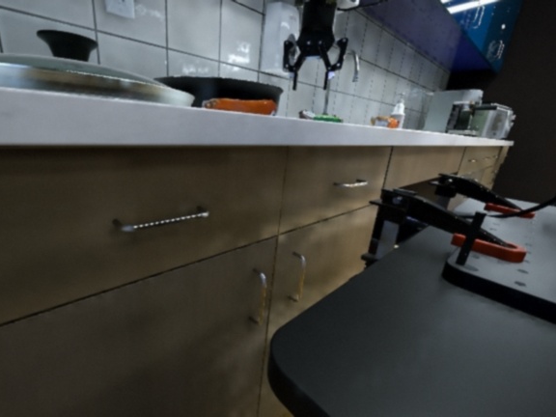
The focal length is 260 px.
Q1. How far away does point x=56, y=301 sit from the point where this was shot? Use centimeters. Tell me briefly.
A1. I'd say 22.4 centimeters.

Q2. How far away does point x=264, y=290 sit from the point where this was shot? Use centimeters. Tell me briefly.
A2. I'd say 43.0 centimeters.

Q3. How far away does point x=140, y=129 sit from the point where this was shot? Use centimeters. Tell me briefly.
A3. I'd say 21.7 centimeters.

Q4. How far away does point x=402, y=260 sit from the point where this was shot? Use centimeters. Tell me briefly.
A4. I'd say 23.2 centimeters.

